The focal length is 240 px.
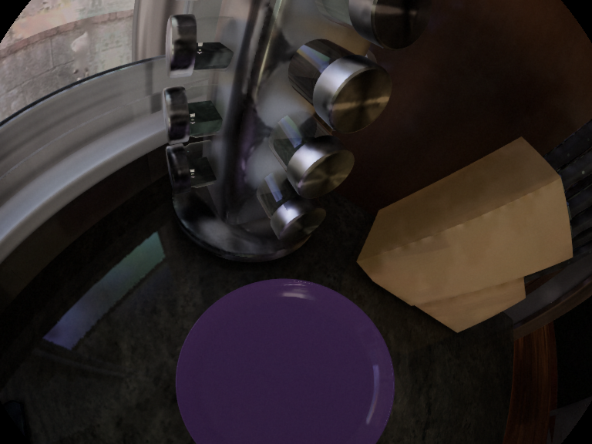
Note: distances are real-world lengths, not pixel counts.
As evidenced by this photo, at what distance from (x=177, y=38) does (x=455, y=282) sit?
0.995 ft

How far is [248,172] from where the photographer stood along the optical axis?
18.5cm

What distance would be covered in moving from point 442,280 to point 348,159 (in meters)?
0.162

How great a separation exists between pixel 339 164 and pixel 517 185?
0.154m

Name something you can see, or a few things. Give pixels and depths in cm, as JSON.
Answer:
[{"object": "spice jar", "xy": [190, 34], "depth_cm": 10.0}, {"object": "wooden knife block", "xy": [480, 242], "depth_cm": 16.3}]

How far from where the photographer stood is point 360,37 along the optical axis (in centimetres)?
12.7

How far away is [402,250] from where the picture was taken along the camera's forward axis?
21.3cm

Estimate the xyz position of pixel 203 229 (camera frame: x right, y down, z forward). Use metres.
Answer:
(-0.091, 0.007, 0.223)

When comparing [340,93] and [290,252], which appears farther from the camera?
[290,252]

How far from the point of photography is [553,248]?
11.9 cm

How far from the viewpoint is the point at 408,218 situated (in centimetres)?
24.4

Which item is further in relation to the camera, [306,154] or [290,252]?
[290,252]

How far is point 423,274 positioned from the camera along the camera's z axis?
0.216 metres

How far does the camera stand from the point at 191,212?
0.756ft

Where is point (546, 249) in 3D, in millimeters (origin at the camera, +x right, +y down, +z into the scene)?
(219, 24, 125)

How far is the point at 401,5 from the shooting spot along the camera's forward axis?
69 mm

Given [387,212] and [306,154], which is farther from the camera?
[387,212]

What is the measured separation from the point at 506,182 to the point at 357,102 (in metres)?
0.157
